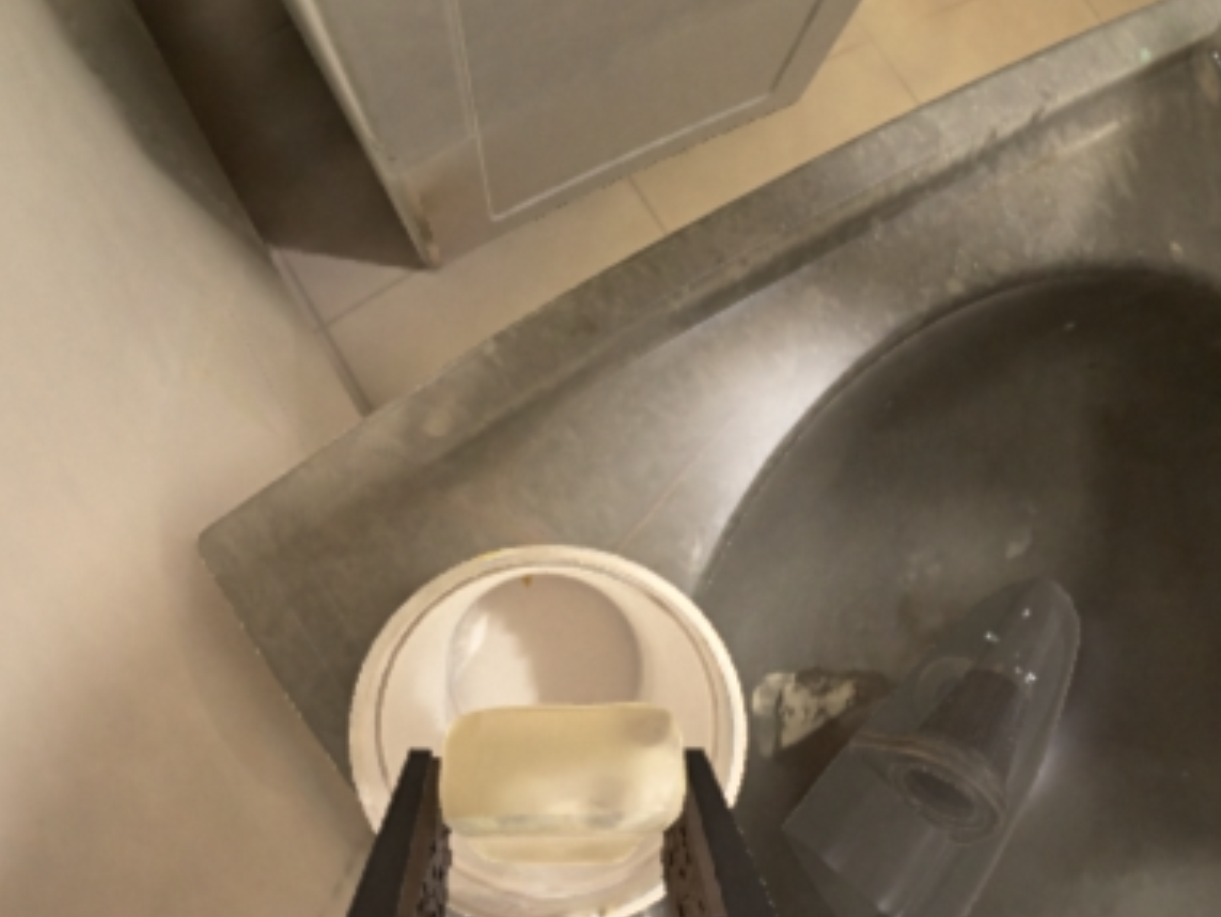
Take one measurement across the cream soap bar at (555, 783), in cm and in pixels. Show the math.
True span: about 3.7 cm
Endpoints: (439, 783), (685, 783)
Span in the image = 685 - 439 = 246 px
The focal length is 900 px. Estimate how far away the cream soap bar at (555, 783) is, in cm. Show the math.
Distance = focal length * true span / span in the image = 900 * 3.7 / 246 = 13.5 cm
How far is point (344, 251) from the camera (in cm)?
112.6
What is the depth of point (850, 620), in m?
0.535
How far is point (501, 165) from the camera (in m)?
0.888
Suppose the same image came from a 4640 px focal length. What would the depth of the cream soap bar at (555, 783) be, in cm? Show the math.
Distance = focal length * true span / span in the image = 4640 * 3.7 / 246 = 69.8 cm
